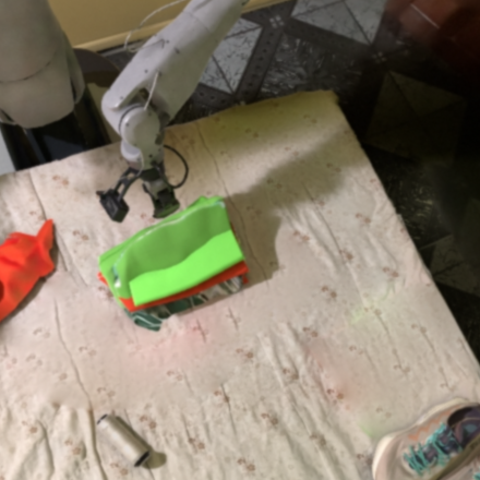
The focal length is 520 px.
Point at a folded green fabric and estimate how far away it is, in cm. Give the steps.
Location: (188, 237)
Endpoints: (108, 285), (225, 207)
Span in the image = sqrt((225 - 108)^2 + (285 - 207)^2) = 141 px
Actual span: about 30.0 cm
Distance = focal length * actual span / span in the image = 520 * 30.0 / 141 = 110.6 cm
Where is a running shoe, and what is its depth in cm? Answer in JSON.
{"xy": [403, 451], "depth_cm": 107.2}
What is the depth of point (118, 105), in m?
0.89
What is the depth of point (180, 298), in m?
1.13
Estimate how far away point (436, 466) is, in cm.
104.3
